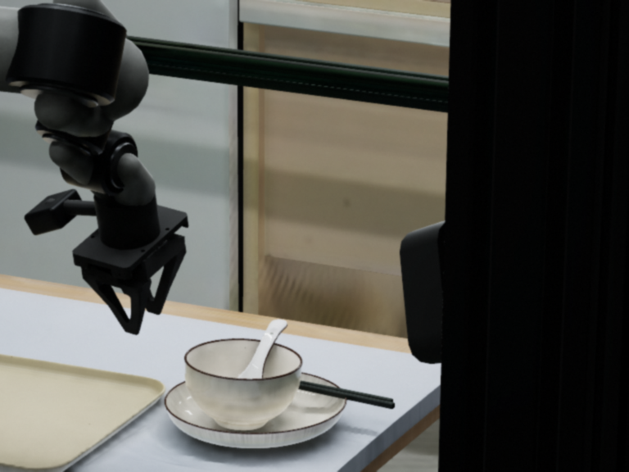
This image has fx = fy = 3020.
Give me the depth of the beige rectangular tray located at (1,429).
about 2.98m
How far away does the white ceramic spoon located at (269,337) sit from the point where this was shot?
about 3.02m
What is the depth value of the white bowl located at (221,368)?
about 3.02m
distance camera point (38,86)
about 2.37m
